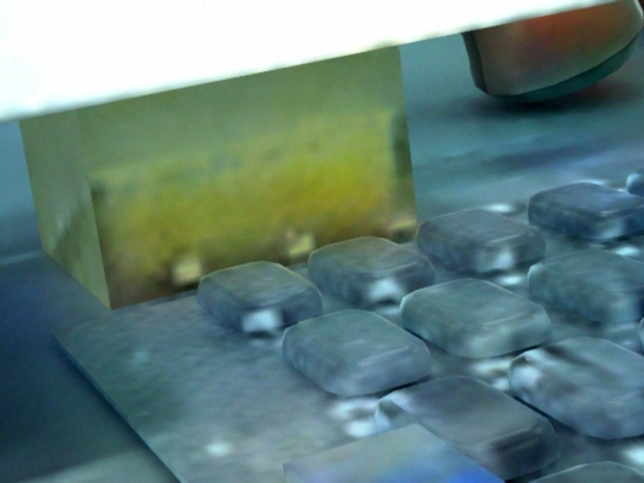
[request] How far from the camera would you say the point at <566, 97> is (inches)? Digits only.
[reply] 24.9
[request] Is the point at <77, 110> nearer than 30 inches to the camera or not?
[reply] yes
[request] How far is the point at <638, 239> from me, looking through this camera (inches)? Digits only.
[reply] 16.2
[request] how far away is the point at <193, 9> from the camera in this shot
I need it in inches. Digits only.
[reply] 12.9
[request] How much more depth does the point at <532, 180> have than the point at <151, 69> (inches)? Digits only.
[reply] 6.9
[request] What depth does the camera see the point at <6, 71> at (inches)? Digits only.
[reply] 12.3
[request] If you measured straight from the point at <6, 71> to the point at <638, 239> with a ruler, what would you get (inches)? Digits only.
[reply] 7.6
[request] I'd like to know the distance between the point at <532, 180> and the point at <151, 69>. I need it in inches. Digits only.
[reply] 8.3
